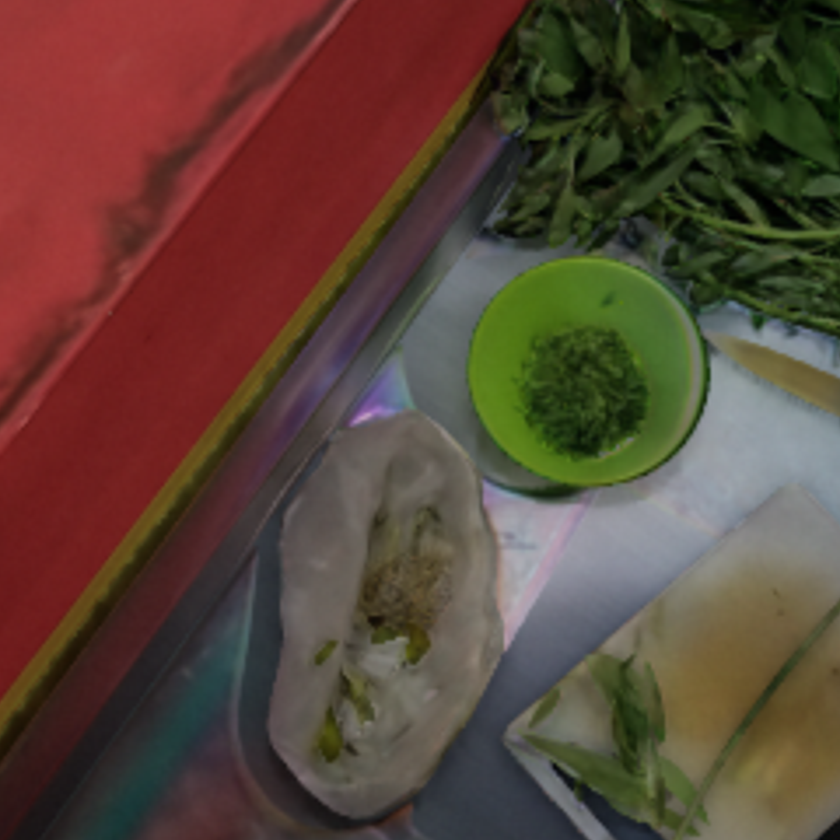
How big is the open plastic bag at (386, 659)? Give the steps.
Real size: about 29.6 cm
Edges: (377, 815), (401, 409)
Size in the image = sqrt((401 - 377)^2 + (815 - 409)^2) = 407 px
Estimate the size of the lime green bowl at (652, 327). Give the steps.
Real size: about 18.3 cm
Edges: (465, 371), (709, 371)
Size in the image = 709 - 465 = 244 px
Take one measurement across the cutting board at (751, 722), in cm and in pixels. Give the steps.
Real size: about 21.2 cm
Edges: (644, 605), (839, 818)
Size in the image = sqrt((839 - 644)^2 + (818 - 605)^2) = 289 px
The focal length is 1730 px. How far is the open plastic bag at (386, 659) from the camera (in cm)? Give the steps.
Distance from the camera = focal length * real size / size in the image = 1730 * 29.6 / 407 = 125.8 cm
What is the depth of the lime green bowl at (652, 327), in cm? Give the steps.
Distance from the camera = focal length * real size / size in the image = 1730 * 18.3 / 244 = 129.8 cm
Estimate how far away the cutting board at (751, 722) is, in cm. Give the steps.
Distance from the camera = focal length * real size / size in the image = 1730 * 21.2 / 289 = 126.9 cm
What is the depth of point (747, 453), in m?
1.34
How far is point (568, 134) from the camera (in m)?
1.30
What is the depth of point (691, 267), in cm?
135.8
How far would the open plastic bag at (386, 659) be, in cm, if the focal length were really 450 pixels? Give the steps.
Distance from the camera = focal length * real size / size in the image = 450 * 29.6 / 407 = 32.7 cm
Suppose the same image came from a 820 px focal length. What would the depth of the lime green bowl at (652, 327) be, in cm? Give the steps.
Distance from the camera = focal length * real size / size in the image = 820 * 18.3 / 244 = 61.5 cm
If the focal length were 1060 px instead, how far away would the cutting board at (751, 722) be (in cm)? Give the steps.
Distance from the camera = focal length * real size / size in the image = 1060 * 21.2 / 289 = 77.8 cm
